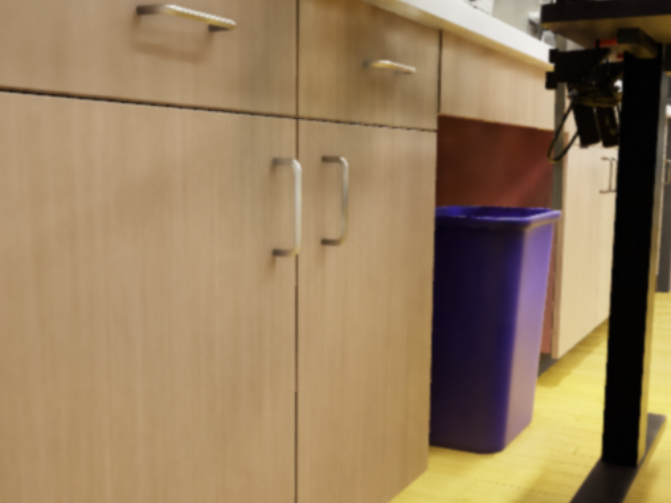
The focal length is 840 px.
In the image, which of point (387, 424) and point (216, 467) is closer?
point (216, 467)

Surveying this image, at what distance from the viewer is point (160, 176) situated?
77.4 centimetres

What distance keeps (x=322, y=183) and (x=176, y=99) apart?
287 millimetres

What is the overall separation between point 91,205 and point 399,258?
0.630 meters

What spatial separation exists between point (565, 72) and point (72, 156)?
881 mm

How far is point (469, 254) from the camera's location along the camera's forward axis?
5.509 feet

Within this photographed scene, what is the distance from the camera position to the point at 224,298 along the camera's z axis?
0.871 metres

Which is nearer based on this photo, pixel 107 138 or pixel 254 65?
pixel 107 138

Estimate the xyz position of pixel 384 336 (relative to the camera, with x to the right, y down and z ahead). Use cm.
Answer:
(7.2, 12.5, 122.6)

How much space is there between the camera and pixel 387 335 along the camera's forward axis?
48.60 inches

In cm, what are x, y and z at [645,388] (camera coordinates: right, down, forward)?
(52.4, 23.2, 140.2)

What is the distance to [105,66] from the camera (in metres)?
0.705

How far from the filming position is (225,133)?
2.810 feet

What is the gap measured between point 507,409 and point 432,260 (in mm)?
523

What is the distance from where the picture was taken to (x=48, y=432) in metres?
0.672

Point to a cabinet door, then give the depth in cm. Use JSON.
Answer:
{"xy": [573, 221], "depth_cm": 227.3}

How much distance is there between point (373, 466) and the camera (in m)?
1.222

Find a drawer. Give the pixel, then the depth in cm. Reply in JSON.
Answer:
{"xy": [377, 76], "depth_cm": 115.4}

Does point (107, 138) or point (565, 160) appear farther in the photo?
point (565, 160)
